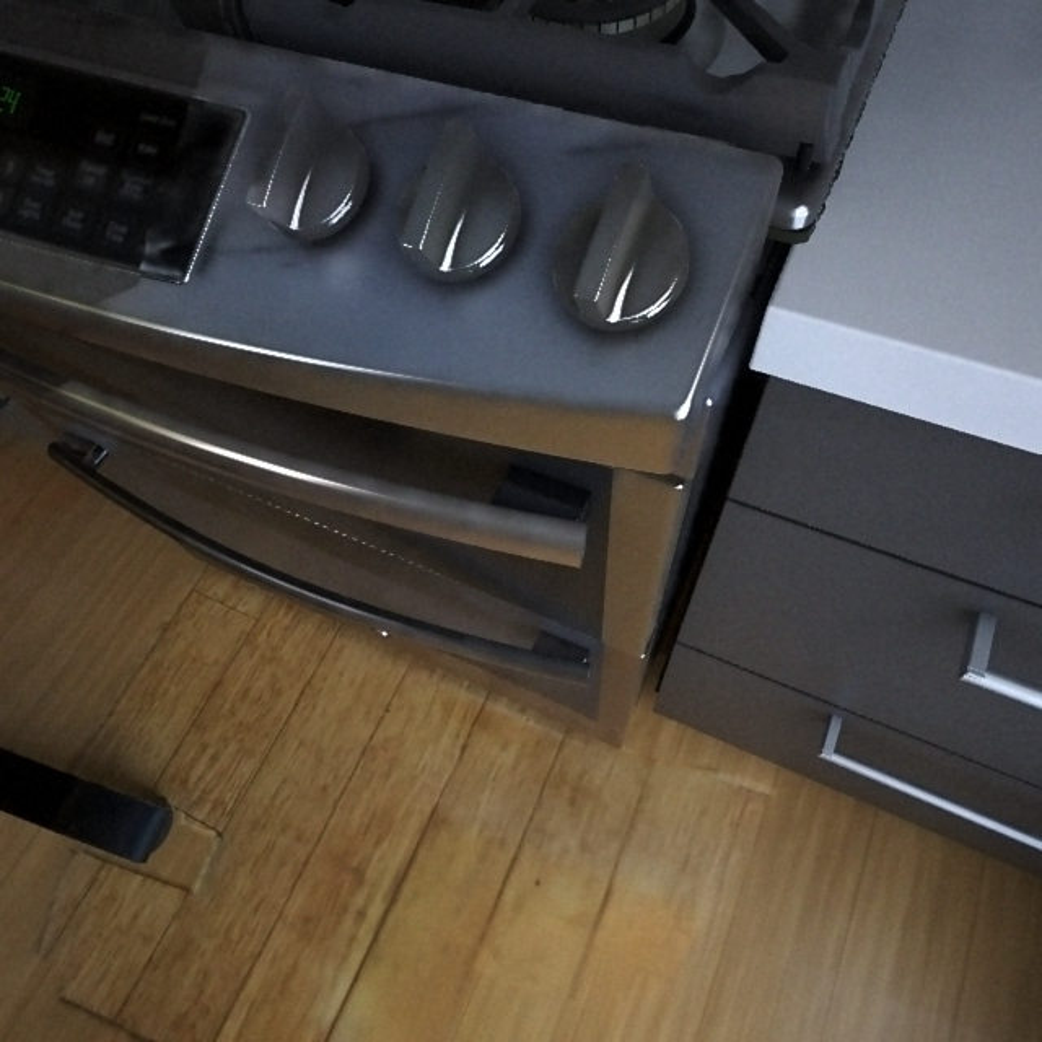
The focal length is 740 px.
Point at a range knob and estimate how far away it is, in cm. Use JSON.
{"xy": [617, 269], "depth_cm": 26.1}
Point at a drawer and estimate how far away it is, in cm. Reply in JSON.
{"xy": [753, 617], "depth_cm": 62.7}
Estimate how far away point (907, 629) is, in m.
0.527
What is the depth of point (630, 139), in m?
0.289
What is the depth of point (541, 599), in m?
0.614
